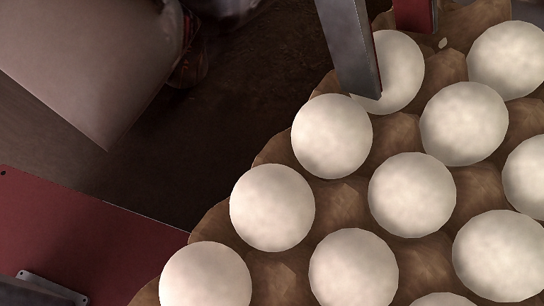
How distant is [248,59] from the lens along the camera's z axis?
1582 millimetres

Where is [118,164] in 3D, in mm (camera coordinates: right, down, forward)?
(-476, 36, 1458)

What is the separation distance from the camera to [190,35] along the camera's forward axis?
1342 millimetres

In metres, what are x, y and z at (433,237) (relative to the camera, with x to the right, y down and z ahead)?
(0.082, 0.043, 0.237)

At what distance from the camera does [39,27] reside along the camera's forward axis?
125.5 cm

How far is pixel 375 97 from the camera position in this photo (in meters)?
0.230

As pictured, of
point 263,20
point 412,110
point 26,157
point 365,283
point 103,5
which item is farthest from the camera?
point 263,20

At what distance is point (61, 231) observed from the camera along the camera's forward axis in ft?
3.484

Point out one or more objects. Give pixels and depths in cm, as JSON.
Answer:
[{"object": "egg", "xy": [319, 136], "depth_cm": 22.3}]

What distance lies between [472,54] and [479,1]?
39 millimetres

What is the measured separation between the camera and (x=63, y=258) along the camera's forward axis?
1.035 m

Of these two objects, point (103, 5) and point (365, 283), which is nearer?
point (365, 283)

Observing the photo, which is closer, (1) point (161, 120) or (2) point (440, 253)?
(2) point (440, 253)

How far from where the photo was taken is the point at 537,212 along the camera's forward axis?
8.83 inches

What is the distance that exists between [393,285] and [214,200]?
1201mm

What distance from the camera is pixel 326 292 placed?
205 millimetres

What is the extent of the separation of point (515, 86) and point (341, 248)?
13.0cm

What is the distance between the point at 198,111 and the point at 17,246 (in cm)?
66.3
